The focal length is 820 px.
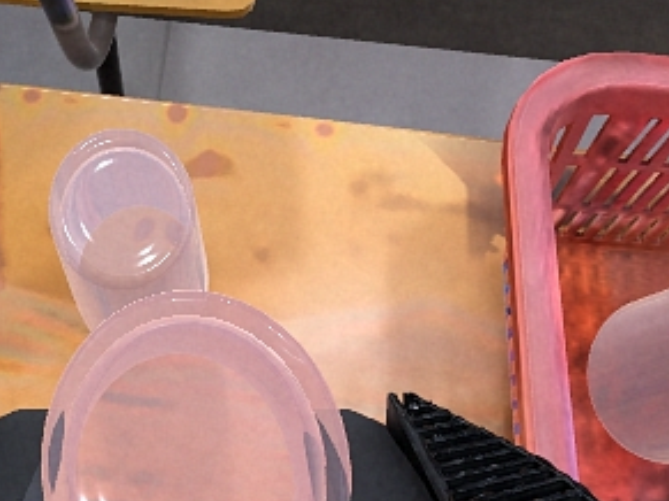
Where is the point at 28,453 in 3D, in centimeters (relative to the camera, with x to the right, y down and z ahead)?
(-5.4, 3.5, 14.3)

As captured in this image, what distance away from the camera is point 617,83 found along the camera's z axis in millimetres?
277

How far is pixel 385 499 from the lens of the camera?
5.38 inches

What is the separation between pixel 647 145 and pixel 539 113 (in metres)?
0.060

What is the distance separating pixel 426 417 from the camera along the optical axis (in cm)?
15.5

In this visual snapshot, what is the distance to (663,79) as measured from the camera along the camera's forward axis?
0.278 meters

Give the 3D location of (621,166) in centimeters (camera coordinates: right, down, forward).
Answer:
(10.2, -3.2, 31.9)

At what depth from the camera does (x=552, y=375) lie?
24.4 centimetres

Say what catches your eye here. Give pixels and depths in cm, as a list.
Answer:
- translucent cup (258,472): 13.5 cm

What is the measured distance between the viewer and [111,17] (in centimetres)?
56.0

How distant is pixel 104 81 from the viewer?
2.018 feet

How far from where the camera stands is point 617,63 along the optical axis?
27.7cm

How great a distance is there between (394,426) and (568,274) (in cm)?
22.6
